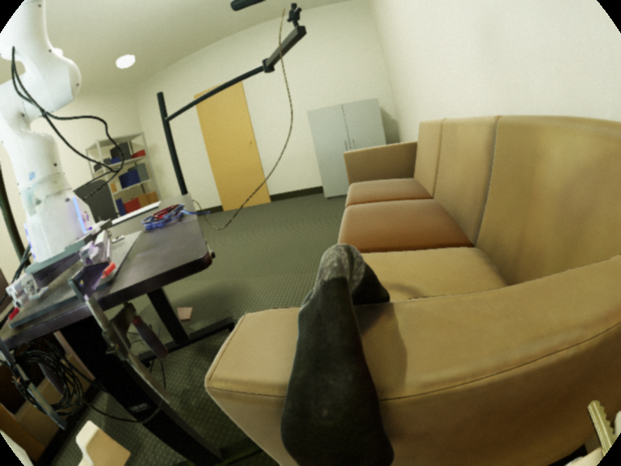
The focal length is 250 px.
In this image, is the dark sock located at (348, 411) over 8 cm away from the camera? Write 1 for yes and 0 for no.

1

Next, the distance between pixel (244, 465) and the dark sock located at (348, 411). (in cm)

82.2 cm

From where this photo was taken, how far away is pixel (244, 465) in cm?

56.3 cm

